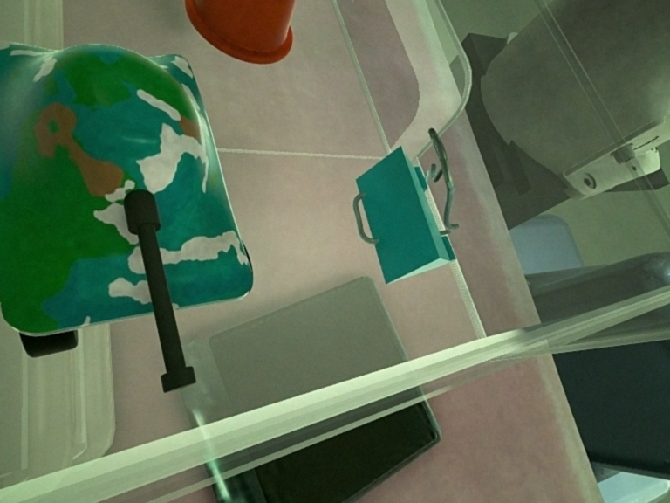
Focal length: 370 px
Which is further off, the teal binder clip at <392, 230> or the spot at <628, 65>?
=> The spot at <628, 65>.
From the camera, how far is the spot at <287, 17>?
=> ~10.1 cm.
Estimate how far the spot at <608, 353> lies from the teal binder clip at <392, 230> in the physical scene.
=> ~40.1 cm.
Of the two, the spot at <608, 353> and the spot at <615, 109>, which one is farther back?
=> The spot at <608, 353>.
